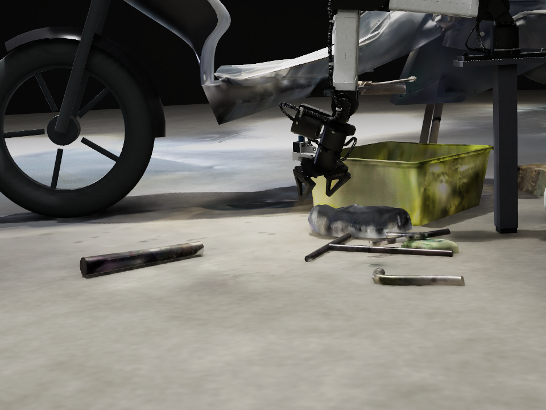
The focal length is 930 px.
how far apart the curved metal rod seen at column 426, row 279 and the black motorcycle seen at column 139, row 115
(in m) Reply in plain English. From the curved metal rod seen at column 426, row 279 to the black motorcycle seen at column 139, row 115 it is 1.14 m.
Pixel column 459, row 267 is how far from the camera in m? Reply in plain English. Pixel column 459, row 267 lies at roughly 1.81 m from the camera.
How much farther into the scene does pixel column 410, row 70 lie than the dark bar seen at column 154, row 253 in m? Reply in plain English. How much farther pixel column 410, row 70 is than the dark bar seen at column 154, row 253 from the camera: 0.57 m.
